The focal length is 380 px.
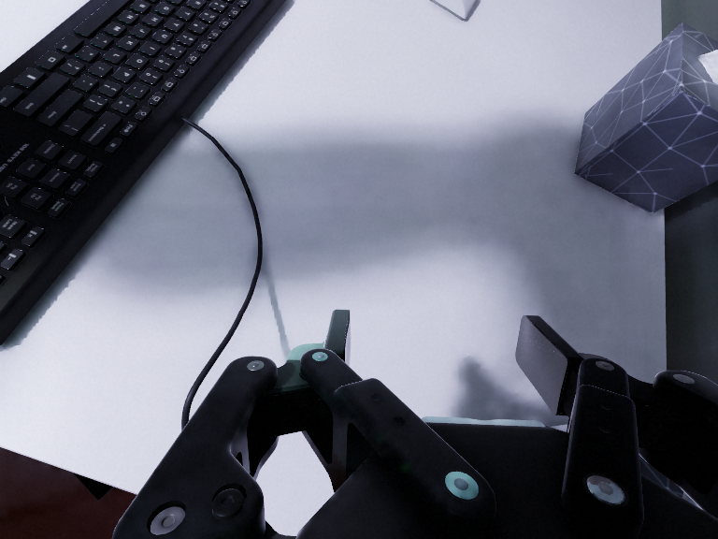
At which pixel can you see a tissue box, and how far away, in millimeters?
(658,105), 348 millimeters

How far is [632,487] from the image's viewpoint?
68 mm

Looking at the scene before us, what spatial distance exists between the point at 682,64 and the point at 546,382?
0.382 meters

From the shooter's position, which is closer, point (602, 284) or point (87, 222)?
point (87, 222)

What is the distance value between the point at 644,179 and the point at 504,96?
18.0cm

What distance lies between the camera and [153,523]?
62mm

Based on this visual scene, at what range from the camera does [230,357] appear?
282 mm

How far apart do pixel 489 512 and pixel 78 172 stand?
34.4cm

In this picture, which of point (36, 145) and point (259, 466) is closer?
point (259, 466)

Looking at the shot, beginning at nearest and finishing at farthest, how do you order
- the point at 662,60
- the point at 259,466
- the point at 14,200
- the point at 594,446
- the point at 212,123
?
the point at 594,446 < the point at 259,466 < the point at 14,200 < the point at 212,123 < the point at 662,60

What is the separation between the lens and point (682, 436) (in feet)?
0.348

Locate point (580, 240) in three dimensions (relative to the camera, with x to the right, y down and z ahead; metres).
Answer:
(0.236, -0.031, 0.406)

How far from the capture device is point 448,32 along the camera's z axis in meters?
0.478

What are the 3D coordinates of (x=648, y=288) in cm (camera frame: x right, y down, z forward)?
(30.8, 2.0, 40.4)

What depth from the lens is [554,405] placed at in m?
0.129

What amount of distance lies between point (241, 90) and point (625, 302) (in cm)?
44.2

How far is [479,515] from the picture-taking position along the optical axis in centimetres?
6.1

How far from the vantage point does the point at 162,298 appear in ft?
0.937
